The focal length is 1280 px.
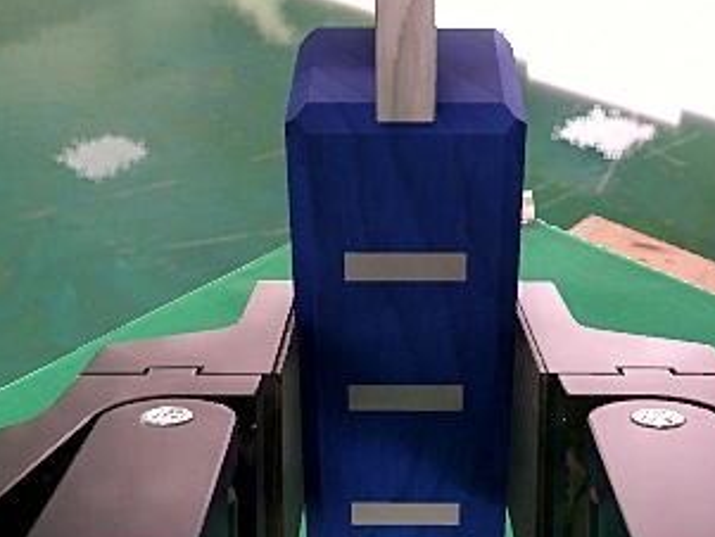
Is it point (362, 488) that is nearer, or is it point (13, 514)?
point (13, 514)

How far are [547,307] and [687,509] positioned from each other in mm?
49

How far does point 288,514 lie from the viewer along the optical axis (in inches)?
4.42

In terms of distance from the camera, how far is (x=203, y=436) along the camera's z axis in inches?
3.50

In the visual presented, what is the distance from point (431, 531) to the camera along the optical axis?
0.134 metres

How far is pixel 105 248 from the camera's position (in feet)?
6.013

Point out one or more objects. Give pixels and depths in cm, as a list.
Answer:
- blue block (397, 279): 11.7 cm

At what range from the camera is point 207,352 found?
10.9 cm

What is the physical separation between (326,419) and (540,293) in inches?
0.98

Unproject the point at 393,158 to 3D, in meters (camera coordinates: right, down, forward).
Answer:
(0.003, -0.010, 0.110)

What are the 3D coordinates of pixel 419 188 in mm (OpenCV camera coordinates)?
(5, -7, 112)

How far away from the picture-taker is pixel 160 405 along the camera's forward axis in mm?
96

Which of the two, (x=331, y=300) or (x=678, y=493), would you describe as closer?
(x=678, y=493)

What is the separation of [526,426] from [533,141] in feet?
6.525

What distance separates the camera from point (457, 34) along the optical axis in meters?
0.122

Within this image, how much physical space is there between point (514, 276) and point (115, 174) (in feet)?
6.412

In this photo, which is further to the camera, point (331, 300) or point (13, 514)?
point (331, 300)

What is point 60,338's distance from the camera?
64.76 inches
